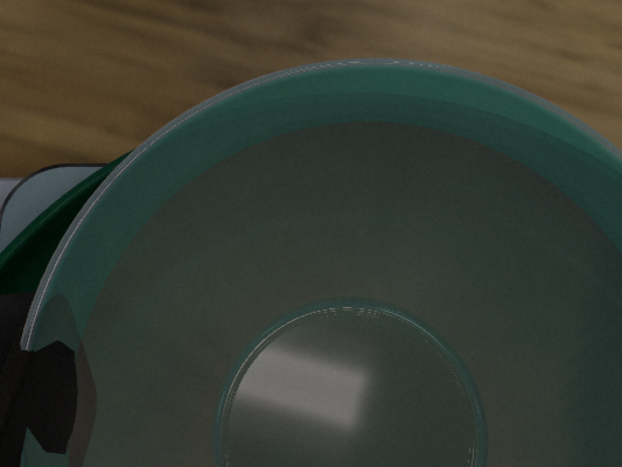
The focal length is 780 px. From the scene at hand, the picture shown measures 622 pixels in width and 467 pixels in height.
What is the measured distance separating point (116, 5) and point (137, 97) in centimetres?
3.2

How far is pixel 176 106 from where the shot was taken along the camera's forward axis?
0.224m

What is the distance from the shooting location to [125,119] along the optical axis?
0.223 metres

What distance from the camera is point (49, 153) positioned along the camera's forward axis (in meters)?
0.219

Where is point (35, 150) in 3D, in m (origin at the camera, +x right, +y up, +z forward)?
(-0.077, 0.023, 0.220)

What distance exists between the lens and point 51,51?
229mm

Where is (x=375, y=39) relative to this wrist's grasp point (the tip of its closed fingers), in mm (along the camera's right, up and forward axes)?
(11, 66, 133)

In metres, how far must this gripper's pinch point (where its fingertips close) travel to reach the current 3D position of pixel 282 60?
0.144

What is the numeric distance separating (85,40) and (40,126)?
0.030m

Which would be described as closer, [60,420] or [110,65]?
[60,420]

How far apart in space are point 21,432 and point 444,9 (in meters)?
0.195

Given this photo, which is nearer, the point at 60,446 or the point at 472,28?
the point at 60,446

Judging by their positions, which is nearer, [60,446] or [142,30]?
[60,446]

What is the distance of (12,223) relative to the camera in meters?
0.187

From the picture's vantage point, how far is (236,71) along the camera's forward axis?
0.748 feet

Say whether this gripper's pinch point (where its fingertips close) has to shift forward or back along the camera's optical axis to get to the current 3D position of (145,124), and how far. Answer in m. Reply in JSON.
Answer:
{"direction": "forward", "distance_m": 0.123}

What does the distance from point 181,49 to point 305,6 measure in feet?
0.130

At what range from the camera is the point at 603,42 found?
0.764 feet

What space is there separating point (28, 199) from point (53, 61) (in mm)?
58

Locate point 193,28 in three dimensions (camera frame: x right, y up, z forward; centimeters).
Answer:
(-3.5, 6.1, 23.2)

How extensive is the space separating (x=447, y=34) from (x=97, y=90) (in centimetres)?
10.4

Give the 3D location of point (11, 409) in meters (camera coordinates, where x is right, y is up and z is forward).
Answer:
(-0.028, -0.016, 0.073)

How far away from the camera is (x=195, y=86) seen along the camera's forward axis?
0.226 metres

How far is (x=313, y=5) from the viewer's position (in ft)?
0.773

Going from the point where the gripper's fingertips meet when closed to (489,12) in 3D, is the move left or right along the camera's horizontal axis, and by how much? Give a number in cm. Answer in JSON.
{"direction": "right", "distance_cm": 4.7}
